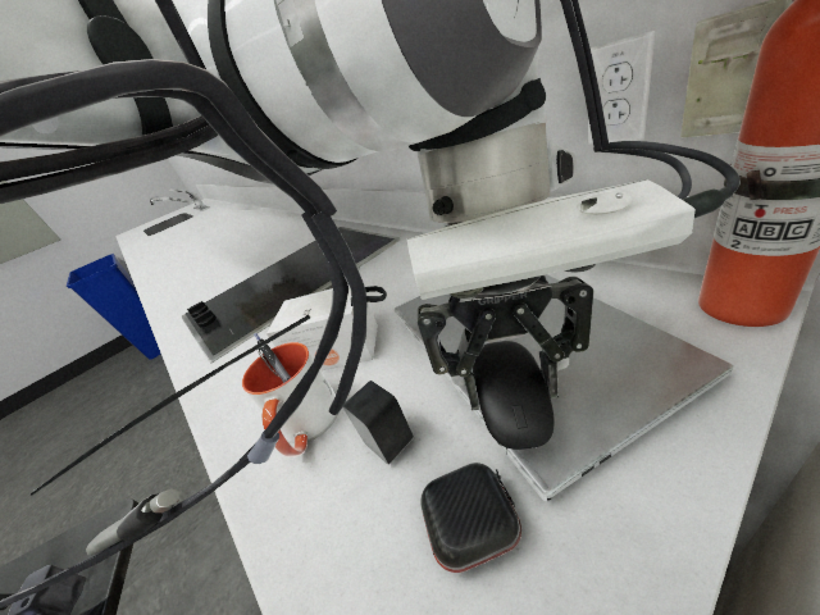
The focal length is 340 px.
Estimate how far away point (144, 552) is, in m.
1.317
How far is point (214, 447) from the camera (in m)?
0.454
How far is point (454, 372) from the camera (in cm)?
30.0
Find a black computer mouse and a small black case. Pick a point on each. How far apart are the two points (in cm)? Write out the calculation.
Black computer mouse: pixel (519, 400), depth ≈ 29.0 cm
Small black case: pixel (487, 531), depth ≈ 25.9 cm
Offset across the image ≈ 9.8 cm
Depth offset = 29.0 - 25.9 = 3.1 cm
Distance = √(offset across the image² + depth offset²) = √(9.8² + 3.1²) = 10.3 cm
